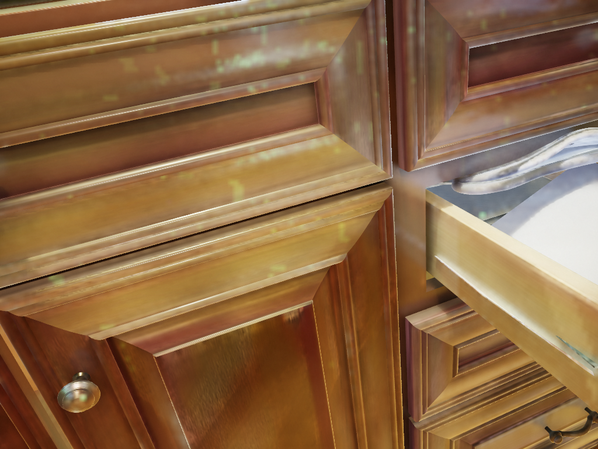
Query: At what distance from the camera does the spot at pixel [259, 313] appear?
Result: 15.6 inches
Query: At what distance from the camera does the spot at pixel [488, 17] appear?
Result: 13.8 inches
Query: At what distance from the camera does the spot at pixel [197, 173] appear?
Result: 12.6 inches
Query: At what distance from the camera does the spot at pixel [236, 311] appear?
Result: 15.3 inches
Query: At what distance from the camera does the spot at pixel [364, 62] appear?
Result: 13.1 inches
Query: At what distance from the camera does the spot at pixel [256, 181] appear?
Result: 13.4 inches
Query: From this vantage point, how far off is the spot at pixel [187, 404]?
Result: 15.9 inches
